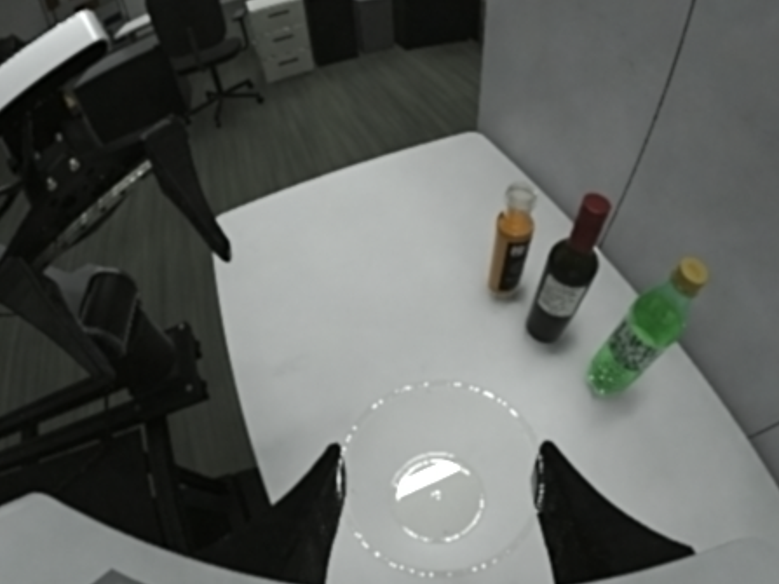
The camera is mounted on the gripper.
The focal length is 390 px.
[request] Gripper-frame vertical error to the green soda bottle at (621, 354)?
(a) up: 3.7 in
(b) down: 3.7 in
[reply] (b) down: 3.7 in
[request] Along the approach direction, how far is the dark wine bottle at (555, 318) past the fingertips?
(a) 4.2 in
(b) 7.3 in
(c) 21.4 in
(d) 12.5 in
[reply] (d) 12.5 in
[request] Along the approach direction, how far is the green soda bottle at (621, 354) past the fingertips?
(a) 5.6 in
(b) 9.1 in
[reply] (b) 9.1 in
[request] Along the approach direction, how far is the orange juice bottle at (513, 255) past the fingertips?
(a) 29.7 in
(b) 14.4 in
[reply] (b) 14.4 in
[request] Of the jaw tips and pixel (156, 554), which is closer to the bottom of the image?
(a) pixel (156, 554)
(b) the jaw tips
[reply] (a) pixel (156, 554)
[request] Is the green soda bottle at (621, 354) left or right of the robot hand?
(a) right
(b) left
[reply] (a) right
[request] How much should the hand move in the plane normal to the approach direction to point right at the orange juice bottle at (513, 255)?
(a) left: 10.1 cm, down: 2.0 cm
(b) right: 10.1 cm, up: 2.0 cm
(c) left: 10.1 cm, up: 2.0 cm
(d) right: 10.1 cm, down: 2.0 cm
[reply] (d) right: 10.1 cm, down: 2.0 cm
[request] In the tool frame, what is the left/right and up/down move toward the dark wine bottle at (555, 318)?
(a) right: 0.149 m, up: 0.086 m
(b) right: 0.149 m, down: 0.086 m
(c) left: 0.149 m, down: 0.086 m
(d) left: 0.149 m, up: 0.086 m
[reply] (b) right: 0.149 m, down: 0.086 m
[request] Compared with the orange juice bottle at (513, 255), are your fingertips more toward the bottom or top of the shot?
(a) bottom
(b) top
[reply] (a) bottom
